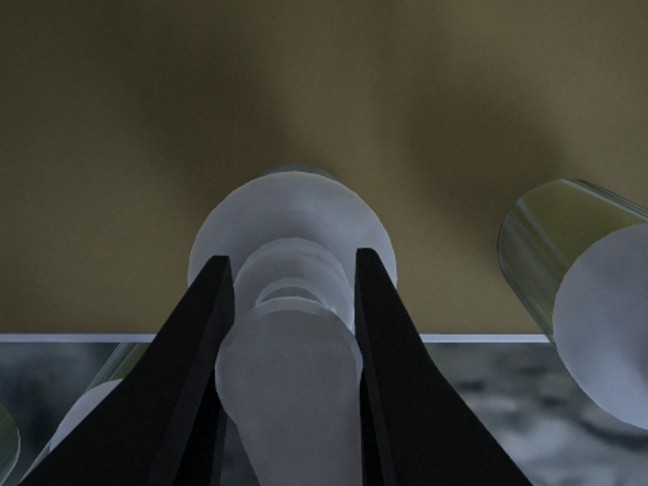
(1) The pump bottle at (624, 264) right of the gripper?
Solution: yes
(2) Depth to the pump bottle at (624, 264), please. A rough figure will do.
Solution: ~18 centimeters
